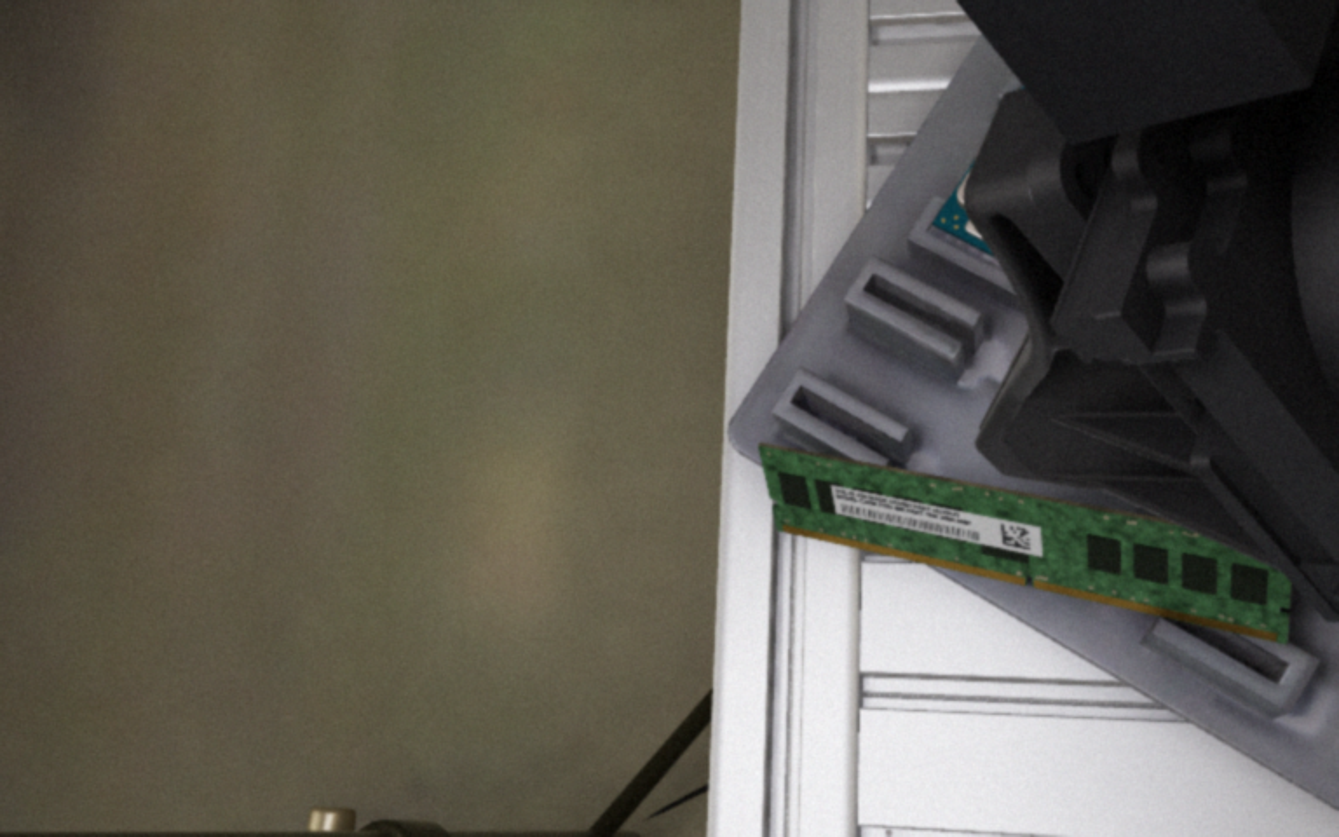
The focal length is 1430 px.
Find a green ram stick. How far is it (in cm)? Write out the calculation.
Position in the image: (1076, 555)
Opposite edges: (765, 478), (1291, 596)
Size in pixels = √((1291 − 765)² + (596 − 478)²) = 539 px
Actual size ≈ 13.2 cm
Distance = focal length × actual size / size in pixels = 1430 × 13.2 / 539 = 35.0 cm
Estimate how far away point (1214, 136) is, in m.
0.18
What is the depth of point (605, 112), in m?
1.30
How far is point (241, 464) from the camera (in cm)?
128.1
